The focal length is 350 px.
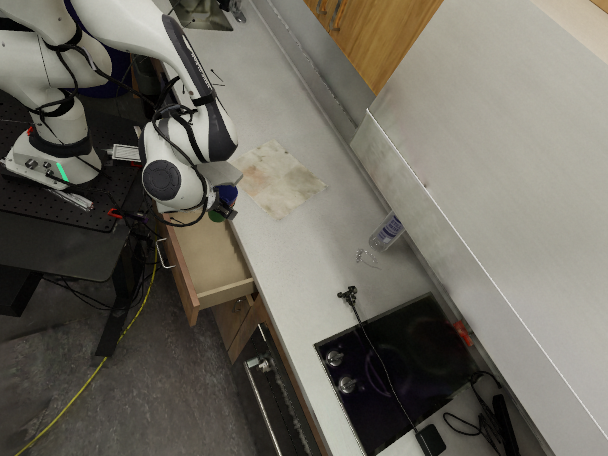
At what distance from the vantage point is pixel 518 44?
39.1 cm

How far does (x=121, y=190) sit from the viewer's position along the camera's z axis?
1.088 meters

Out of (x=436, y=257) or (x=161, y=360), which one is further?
(x=161, y=360)

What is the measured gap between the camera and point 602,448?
1.233 feet

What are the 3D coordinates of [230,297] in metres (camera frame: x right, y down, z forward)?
(-0.237, 0.225, 1.147)

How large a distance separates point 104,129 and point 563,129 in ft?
4.232

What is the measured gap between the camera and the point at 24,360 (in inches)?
58.79

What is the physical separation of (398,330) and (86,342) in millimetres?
1376

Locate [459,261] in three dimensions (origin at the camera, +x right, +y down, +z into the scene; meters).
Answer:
(0.212, 0.046, 0.481)

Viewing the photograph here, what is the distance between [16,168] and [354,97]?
116.2cm

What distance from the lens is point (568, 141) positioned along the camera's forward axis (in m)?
0.365

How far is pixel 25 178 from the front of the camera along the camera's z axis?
96.7 centimetres

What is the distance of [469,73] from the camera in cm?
43.7

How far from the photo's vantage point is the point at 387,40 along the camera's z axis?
81.3 cm

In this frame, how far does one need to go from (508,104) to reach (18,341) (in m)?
1.935

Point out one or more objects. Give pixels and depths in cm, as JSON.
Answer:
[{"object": "clear plastic water bottle", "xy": [376, 238], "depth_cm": 121.4}, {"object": "oven door", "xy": [256, 409], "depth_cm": 134.8}, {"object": "stained cream cloth", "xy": [263, 173], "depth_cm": 129.2}]

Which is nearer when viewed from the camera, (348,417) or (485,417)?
(348,417)

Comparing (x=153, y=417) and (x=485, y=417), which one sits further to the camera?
(x=153, y=417)
